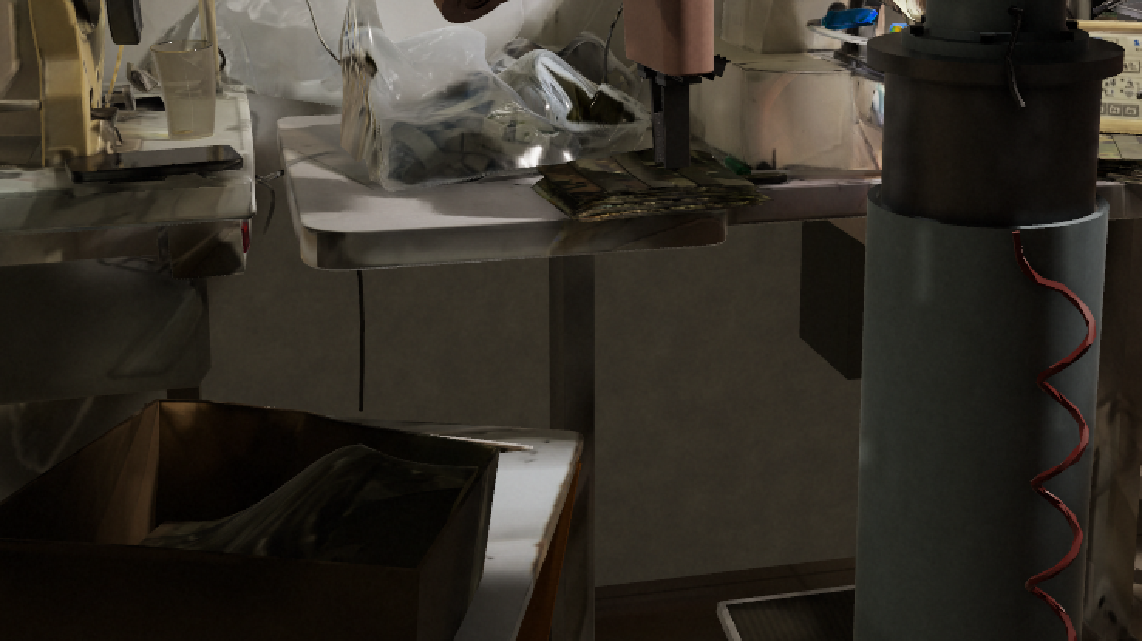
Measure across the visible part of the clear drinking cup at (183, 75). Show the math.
True size ≈ 11.2 cm
Edge pixels: (180, 40), (190, 140)
Size in the image = √((190 - 180)² + (140 - 40)²) = 100 px
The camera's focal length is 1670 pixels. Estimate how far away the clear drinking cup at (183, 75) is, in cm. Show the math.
Distance = focal length · true size / size in the image = 1670 · 11.2 / 100 = 187.0 cm
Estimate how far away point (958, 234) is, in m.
1.17
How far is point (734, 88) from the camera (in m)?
1.78
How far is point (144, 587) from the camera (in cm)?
115.6
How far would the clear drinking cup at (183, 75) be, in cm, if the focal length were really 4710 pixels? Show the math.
Distance = focal length · true size / size in the image = 4710 · 11.2 / 100 = 527.5 cm
